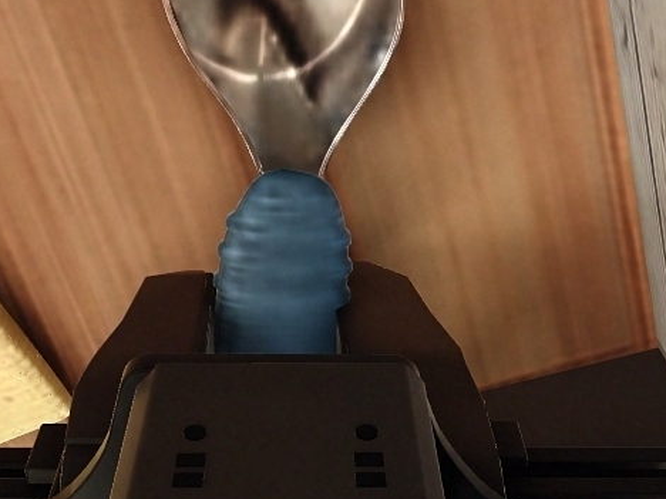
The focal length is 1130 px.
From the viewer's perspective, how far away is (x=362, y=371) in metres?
0.104

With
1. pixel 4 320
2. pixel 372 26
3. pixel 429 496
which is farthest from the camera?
pixel 4 320

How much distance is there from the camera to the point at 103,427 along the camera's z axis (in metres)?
0.132

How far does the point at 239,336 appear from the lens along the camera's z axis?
162 mm

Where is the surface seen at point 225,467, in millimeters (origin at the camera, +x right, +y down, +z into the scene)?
(-9, 18, 91)

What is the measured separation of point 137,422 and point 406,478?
0.080 feet

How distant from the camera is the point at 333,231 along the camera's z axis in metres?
0.157

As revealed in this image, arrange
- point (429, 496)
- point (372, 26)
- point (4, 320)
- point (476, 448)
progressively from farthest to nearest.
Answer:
1. point (4, 320)
2. point (372, 26)
3. point (476, 448)
4. point (429, 496)

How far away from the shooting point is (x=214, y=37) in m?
0.154

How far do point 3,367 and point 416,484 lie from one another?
0.119 meters

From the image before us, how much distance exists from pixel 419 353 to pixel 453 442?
0.062 ft

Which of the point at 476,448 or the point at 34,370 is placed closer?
the point at 476,448

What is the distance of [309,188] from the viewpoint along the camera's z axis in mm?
155

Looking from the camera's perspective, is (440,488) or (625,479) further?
(625,479)

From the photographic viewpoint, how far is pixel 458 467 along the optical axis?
0.110 metres

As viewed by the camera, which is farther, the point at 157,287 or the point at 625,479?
the point at 157,287

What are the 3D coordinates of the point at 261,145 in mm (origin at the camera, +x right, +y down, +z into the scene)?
(-10, -14, 156)

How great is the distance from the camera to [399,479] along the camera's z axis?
0.090m

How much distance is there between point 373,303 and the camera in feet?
0.532

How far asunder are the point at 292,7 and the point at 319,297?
0.131 feet

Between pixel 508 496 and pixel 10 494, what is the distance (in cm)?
5.9

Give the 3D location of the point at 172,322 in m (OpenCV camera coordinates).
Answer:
(-0.022, 0.010, 0.156)

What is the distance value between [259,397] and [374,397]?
0.034 feet
